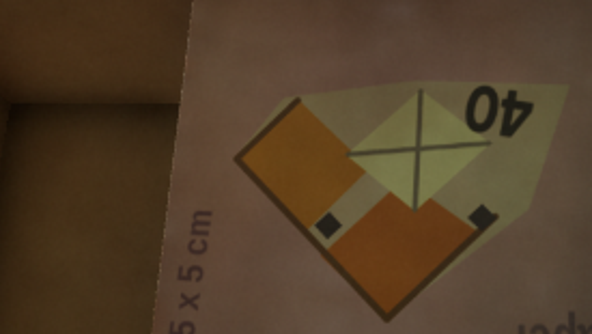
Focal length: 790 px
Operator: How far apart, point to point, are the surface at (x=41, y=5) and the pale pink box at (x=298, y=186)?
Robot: 6.4cm
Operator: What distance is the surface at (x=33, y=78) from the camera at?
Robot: Its depth is about 16.7cm.
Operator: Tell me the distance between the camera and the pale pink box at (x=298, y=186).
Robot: Looks like 10.3cm.
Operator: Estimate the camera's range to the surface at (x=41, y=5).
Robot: Roughly 14.0cm from the viewpoint.
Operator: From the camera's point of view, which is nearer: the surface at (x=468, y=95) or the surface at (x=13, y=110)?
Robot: The surface at (x=468, y=95) is closer.
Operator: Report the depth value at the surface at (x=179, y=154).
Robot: 10.8cm.
